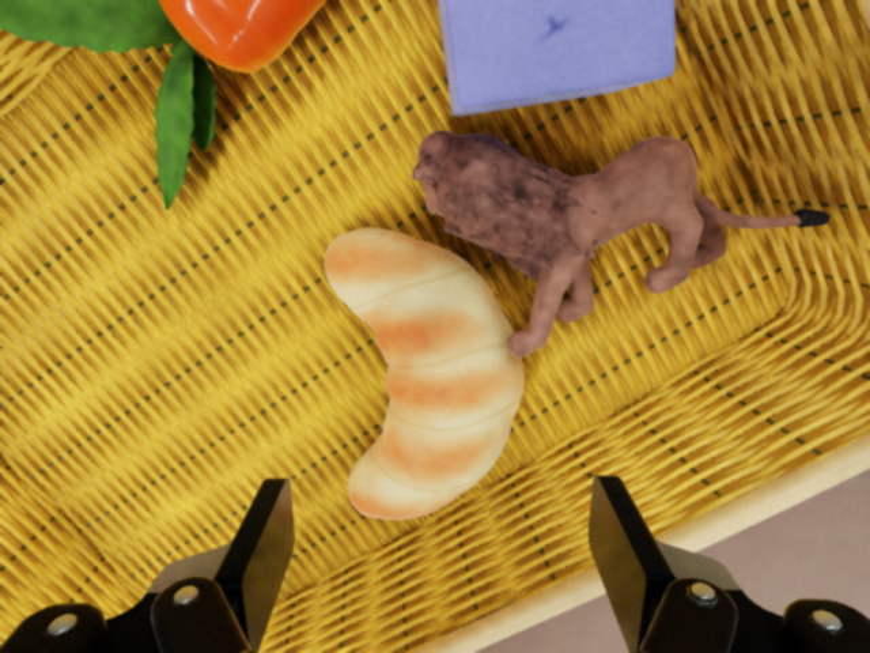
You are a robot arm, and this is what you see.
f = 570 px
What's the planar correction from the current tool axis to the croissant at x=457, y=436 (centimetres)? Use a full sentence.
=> The sideways and vertical offset from the gripper's axis to the croissant at x=457, y=436 is 0.7 centimetres to the right and 1.4 centimetres down.
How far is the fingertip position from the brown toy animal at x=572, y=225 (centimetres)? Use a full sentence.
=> The distance from the fingertips to the brown toy animal at x=572, y=225 is 9.8 centimetres.
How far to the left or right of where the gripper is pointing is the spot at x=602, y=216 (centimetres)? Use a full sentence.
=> The TCP must translate sideways to align with the spot at x=602, y=216, by 5.6 centimetres to the right.
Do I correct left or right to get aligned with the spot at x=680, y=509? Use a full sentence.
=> Aligning the TCP with the spot at x=680, y=509 requires a shift to the right.
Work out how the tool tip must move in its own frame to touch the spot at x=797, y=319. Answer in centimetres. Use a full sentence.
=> In the gripper's own frame, the offset from the fingertips to the spot at x=797, y=319 is 14.6 centimetres to the right, 2.2 centimetres up and 8.6 centimetres forward.
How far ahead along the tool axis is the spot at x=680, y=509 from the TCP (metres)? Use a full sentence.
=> Moving straight along its axis, the tool tip reaches the level of the spot at x=680, y=509 after 0.043 metres.
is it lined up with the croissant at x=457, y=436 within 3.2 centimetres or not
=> Yes.
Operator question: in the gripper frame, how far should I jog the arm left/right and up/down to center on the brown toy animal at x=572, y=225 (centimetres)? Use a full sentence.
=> Aligning the claw with the brown toy animal at x=572, y=225 in the gripper's frame takes 4.5 centimetres to the right and 6.4 centimetres up.
